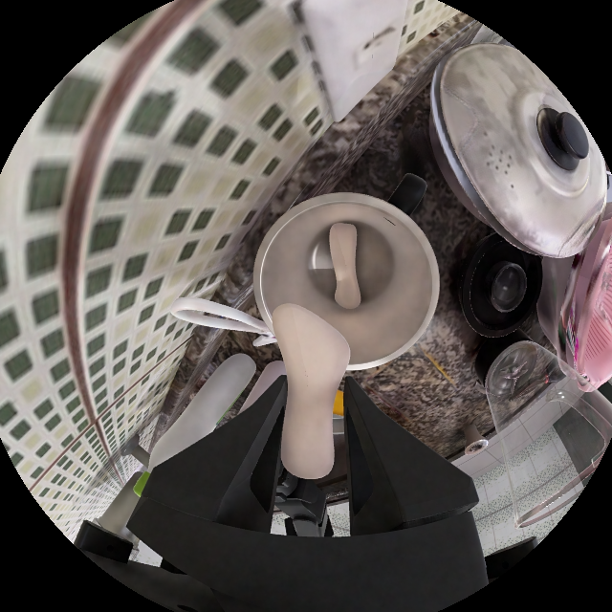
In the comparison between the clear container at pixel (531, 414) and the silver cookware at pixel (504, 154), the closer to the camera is the silver cookware.
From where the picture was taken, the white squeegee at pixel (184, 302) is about 5.2 inches away.
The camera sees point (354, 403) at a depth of 3.0 inches.
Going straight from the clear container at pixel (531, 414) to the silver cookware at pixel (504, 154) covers 8.5 inches.
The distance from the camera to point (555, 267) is 5.8 inches.
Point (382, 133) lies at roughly 7.3 inches from the camera.
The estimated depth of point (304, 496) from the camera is 10.6 inches.
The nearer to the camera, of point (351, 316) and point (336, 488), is point (351, 316).
